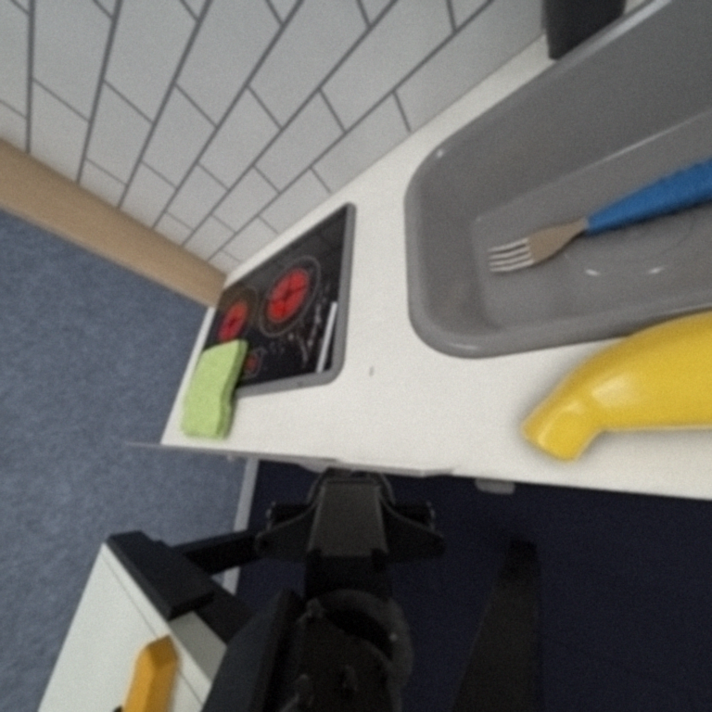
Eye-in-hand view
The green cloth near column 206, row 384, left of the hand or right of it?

Left.

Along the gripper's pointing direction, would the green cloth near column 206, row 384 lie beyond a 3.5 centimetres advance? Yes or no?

Yes.

